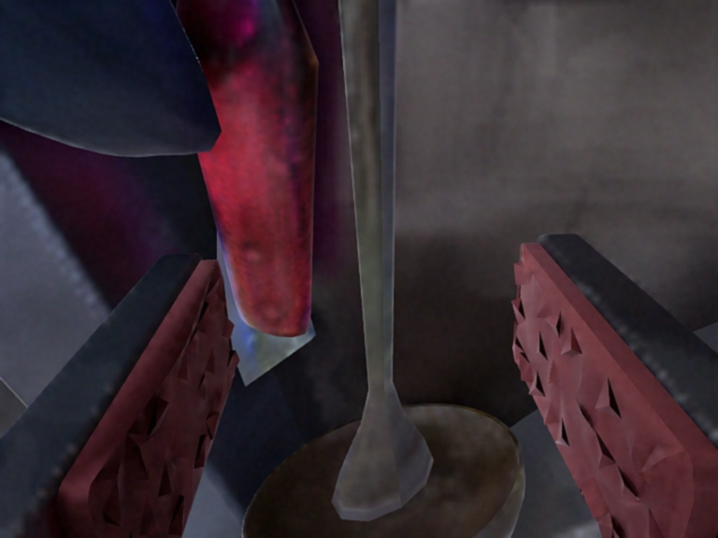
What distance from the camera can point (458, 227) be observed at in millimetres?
176

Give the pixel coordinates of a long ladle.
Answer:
[382, 459]

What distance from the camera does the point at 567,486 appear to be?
0.586 ft

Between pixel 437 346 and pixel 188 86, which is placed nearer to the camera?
pixel 188 86

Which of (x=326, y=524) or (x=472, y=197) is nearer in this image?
(x=472, y=197)

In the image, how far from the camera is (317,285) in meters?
0.22

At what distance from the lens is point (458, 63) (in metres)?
0.14

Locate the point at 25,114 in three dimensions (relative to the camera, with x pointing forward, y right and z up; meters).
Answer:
(0.111, -0.064, 0.030)

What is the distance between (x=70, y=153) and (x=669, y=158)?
0.490ft

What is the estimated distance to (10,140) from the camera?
13.1cm

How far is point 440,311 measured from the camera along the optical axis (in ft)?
0.66

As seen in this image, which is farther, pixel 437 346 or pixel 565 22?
pixel 437 346

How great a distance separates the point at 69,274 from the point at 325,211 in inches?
3.08

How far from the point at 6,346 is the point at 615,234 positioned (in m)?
0.19

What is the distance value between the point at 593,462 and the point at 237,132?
126mm

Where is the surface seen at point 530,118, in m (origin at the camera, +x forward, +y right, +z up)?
(0.146, 0.043, 0.038)

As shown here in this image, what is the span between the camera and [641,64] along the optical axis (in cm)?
12.9

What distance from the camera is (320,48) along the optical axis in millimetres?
154
